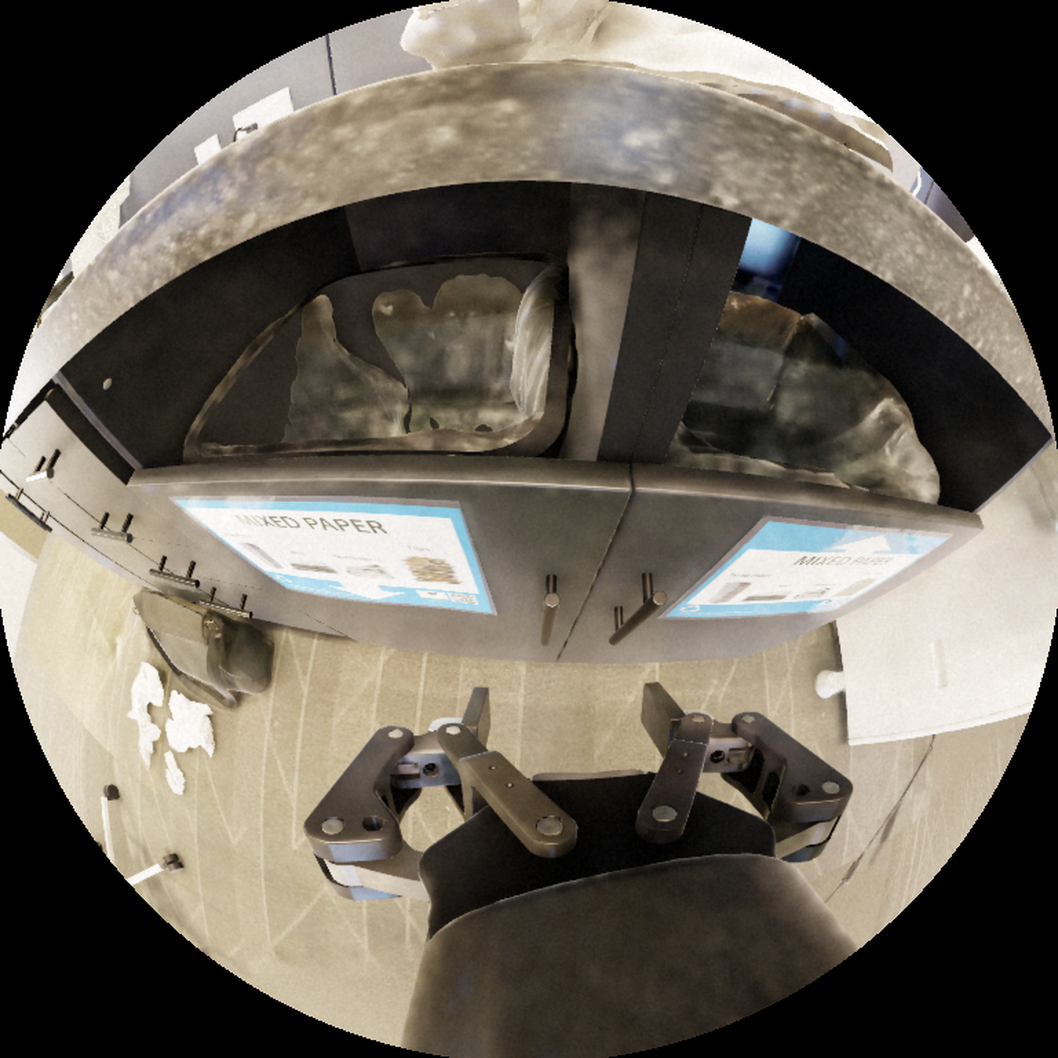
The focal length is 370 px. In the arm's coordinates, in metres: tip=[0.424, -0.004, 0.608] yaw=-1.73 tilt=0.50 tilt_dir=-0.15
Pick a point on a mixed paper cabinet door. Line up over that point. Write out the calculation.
Mixed paper cabinet door: pixel (441, 532)
Spot straight below the gripper: (538, 710)
Error right in the image ~ -0.077 m
Error up in the image ~ 0.108 m
Image right, in the arm's axes = (cos(yaw), sin(yaw)) = (cos(-1.73), sin(-1.73)) = (-0.159, -0.987)
Image up, in the arm's axes = (-sin(yaw), cos(yaw)) = (0.987, -0.159)
Move = error right * image right + error up * image up = -0.077 * (-0.159, -0.987) + 0.108 * (0.987, -0.159) = (0.119, 0.059) m
New position = tip + move = (0.424, -0.004) + (0.119, 0.059) = (0.543, 0.055) m
Distance to move = sqrt(0.119**2 + 0.059**2) = 0.133 m
Lined up to begin with (within 0.02 m)? 0.133 >= 0.02, so no
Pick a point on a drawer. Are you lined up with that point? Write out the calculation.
Drawer: pixel (116, 469)
Spot straight below the gripper: (538, 710)
Error right in the image ~ -0.422 m
Error up in the image ~ 0.137 m
Image right, in the arm's axes = (cos(yaw), sin(yaw)) = (cos(-1.73), sin(-1.73)) = (-0.159, -0.987)
Image up, in the arm's axes = (-sin(yaw), cos(yaw)) = (0.987, -0.159)
Move = error right * image right + error up * image up = -0.422 * (-0.159, -0.987) + 0.137 * (0.987, -0.159) = (0.202, 0.395) m
New position = tip + move = (0.424, -0.004) + (0.202, 0.395) = (0.626, 0.391) m
Distance to move = sqrt(0.202**2 + 0.395**2) = 0.444 m
Lined up (within 0.02 m)? 0.444 >= 0.02, so no
